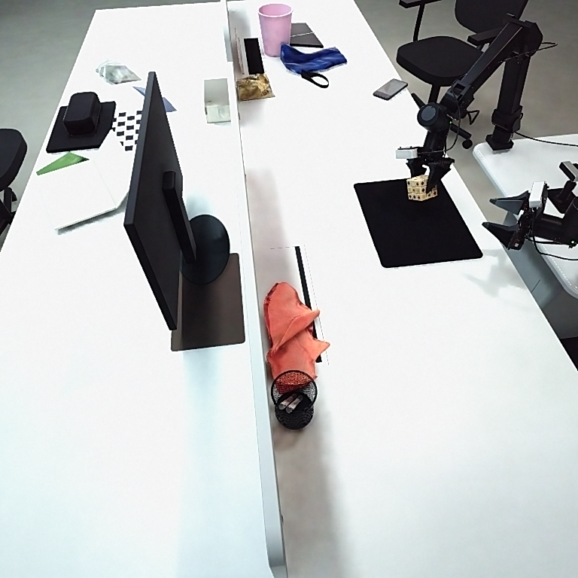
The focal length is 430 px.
Estimate the extra distance from the camera to the multicoloured cube seen at <418, 184> compared with the black mesh pen holder seen at <295, 423>. Answer in centimetres. No need to be exact. 30 centimeters
Which is the closer of the two, the monitor seen at <156, 244> or the orange cloth seen at <294, 344>? The monitor
the depth at the gold patterned bag seen at <259, 84> (centimetres)? No need to be exact. 169 centimeters
Pixel <32, 485> — depth (centimetres)? No need to be exact. 83 centimeters
How far away does pixel <489, 197> sit from the point where this was shot (centimetres)? No need to be exact. 247 centimeters
If I drew a straight line from the orange cloth seen at <294, 344> to the multicoloured cube seen at <418, 184>, how long would it be (centimetres)? No need to be exact. 57 centimeters
